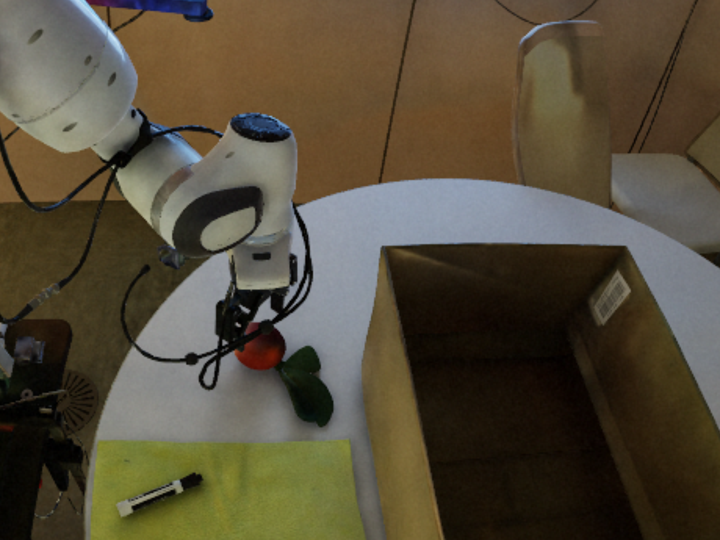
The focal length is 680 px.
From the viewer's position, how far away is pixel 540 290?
94.8 centimetres

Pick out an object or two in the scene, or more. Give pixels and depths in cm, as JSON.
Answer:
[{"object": "brown cardboard box", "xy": [534, 517], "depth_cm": 86.9}]

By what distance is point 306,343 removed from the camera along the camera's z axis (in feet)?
3.475

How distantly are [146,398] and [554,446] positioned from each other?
1.999 ft

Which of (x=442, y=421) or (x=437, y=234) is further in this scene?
(x=437, y=234)

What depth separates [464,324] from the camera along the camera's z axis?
3.221ft

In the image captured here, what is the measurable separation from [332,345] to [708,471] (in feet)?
1.943

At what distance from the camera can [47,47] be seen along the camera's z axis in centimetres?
45.0

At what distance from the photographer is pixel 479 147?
2.303 meters

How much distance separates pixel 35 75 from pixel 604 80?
157.8cm

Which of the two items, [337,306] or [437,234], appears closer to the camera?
[337,306]

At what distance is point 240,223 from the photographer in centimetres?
72.9

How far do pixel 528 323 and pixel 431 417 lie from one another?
203 mm

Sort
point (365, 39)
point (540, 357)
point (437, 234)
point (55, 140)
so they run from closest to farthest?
point (55, 140)
point (540, 357)
point (437, 234)
point (365, 39)

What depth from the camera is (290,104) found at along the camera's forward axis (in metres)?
2.147

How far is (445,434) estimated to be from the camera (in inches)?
37.50

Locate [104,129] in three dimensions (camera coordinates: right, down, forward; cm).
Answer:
(-21.4, -12.1, 53.7)

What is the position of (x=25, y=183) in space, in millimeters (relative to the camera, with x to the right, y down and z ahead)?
(-1207, -338, 2262)
